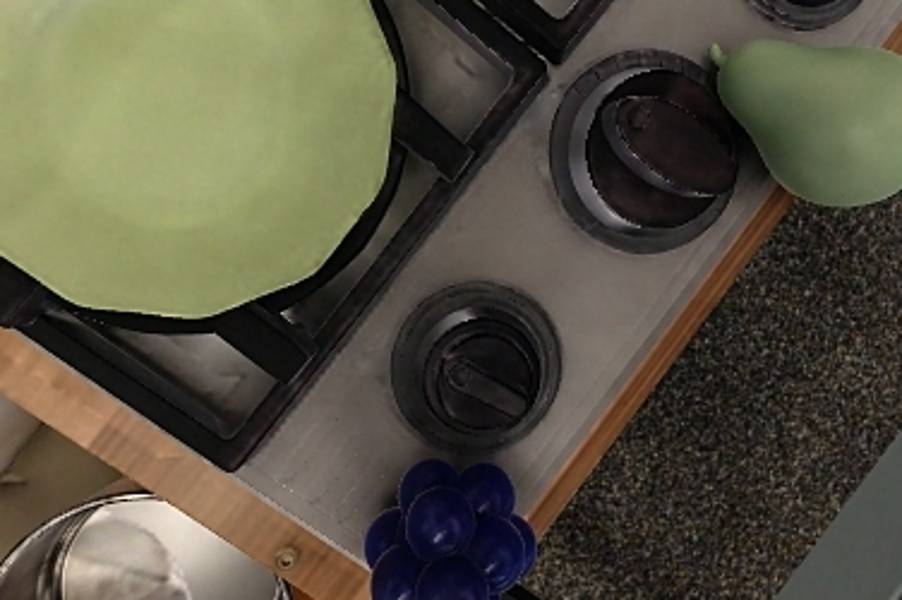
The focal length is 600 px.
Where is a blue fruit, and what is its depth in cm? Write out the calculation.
Location: (445, 550)
Endpoints: (386, 510), (511, 585)
Size in pixels = sqrt((511 - 386)^2 + (585 - 510)^2) = 146 px
Real size ≈ 3.8 cm
Distance = focal length * real size / size in pixels = 600 * 3.8 / 146 = 15.6 cm
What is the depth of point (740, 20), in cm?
17.8
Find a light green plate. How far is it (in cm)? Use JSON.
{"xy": [157, 123], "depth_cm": 13.6}
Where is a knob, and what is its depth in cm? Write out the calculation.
Location: (473, 378)
Endpoints: (478, 307), (478, 436)
Size in pixels = 436 - 307 = 129 px
Real size ≈ 3.5 cm
Distance = focal length * real size / size in pixels = 600 * 3.5 / 129 = 16.3 cm
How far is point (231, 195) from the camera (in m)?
0.14
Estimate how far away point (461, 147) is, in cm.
15.0
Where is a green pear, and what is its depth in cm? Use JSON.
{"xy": [879, 128], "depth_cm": 14.1}
